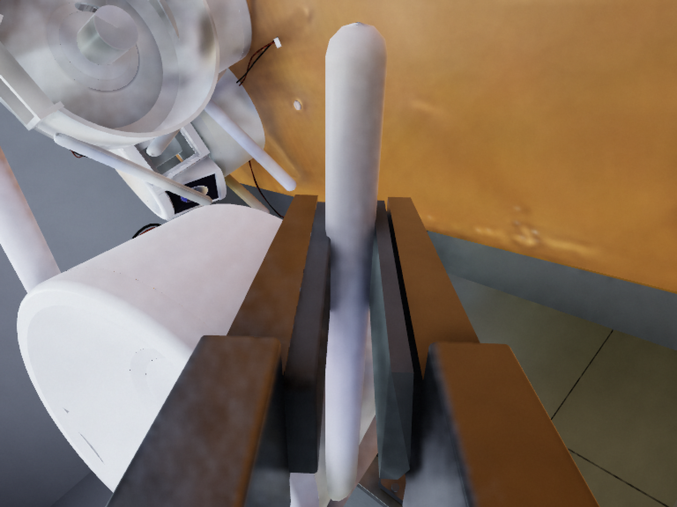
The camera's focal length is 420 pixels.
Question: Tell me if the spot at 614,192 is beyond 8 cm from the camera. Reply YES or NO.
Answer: YES

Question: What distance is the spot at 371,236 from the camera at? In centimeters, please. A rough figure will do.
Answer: about 6 cm

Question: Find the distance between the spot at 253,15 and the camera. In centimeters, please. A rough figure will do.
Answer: about 26 cm

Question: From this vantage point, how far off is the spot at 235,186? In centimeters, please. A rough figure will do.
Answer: about 41 cm

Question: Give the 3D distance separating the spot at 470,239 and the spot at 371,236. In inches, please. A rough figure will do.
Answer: about 8 in

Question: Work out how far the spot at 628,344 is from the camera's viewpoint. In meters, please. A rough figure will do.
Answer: about 1.14 m

